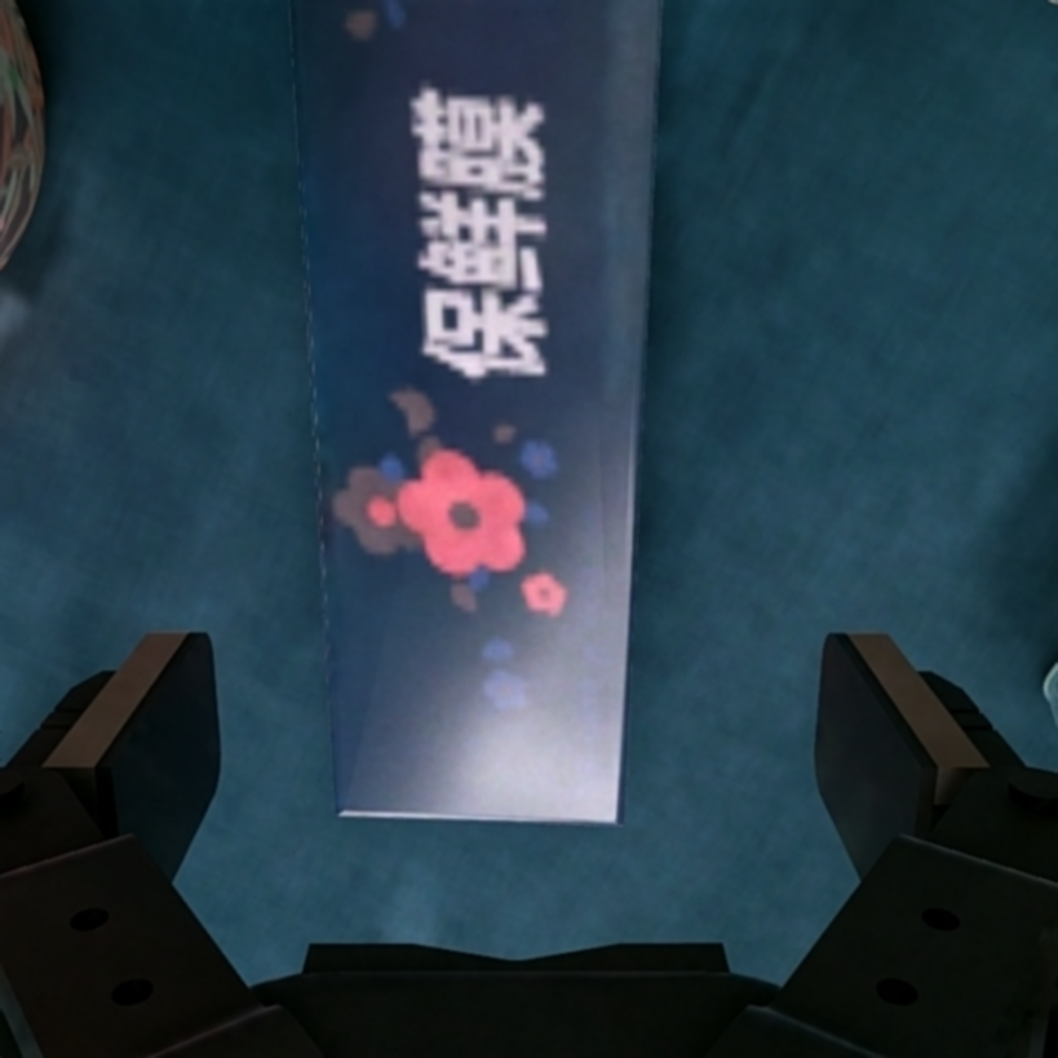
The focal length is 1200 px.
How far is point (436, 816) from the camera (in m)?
0.21
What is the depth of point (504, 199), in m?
0.18
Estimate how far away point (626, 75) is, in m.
0.18
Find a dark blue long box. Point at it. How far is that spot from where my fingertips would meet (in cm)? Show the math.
Where the fingertips would meet: pixel (518, 692), depth: about 15.5 cm
Dark blue long box: pixel (434, 424), depth: about 19.2 cm
Forward = object depth - fingertip depth = 19.2 - 15.5 = 3.7 cm
Right of the fingertips: about -1.4 cm
Down from the fingertips: about -3.8 cm
Distance = sqrt(forward^2 + right^2 + down^2) = sqrt(3.7^2 + (-1.4)^2 + (-3.8)^2) = 5.5 cm
